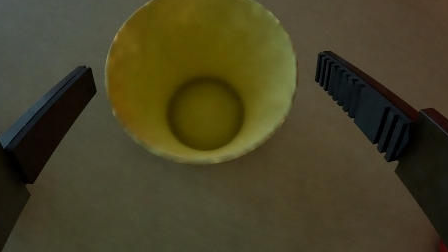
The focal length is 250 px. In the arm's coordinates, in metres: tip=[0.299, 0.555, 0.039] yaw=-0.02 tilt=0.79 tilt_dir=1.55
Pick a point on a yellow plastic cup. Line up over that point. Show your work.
Yellow plastic cup: pixel (176, 58)
Going straight down, the gripper lands at: (208, 117)
Gap right in the picture ≈ -0.017 m
Gap up in the picture ≈ 0.029 m
Picture right, in the arm's axes = (cos(yaw), sin(yaw)) = (cos(-0.02), sin(-0.02)) = (1.000, -0.020)
Picture up, in the arm's axes = (-sin(yaw), cos(yaw)) = (0.020, 1.000)
Move = gap right * picture right + gap up * picture up = -0.017 * (1.000, -0.020) + 0.029 * (0.020, 1.000) = (-0.016, 0.029) m
Target = tip + move = (0.299, 0.555) + (-0.016, 0.029) = (0.283, 0.584) m
Distance to move = sqrt((-0.016)^2 + 0.029^2) = 0.033 m
Lined up to begin with (within 0.02 m)? 0.033 >= 0.02, so no
